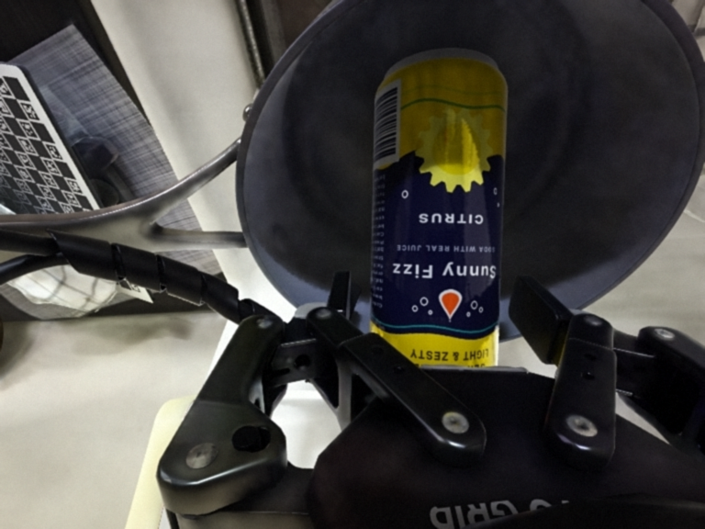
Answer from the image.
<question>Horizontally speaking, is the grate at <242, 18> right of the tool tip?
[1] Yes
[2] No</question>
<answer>2</answer>
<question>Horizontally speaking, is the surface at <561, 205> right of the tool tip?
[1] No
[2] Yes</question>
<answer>2</answer>
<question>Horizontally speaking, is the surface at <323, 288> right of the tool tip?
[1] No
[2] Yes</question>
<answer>1</answer>
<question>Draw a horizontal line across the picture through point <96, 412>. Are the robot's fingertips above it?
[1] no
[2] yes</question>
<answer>2</answer>
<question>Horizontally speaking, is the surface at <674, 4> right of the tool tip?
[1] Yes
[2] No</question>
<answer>1</answer>
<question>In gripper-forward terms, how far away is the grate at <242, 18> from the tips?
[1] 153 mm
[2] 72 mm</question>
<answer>2</answer>
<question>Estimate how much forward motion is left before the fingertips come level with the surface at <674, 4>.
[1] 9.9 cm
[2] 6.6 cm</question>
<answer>2</answer>
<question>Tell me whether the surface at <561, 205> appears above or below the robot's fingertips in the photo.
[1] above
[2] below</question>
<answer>1</answer>
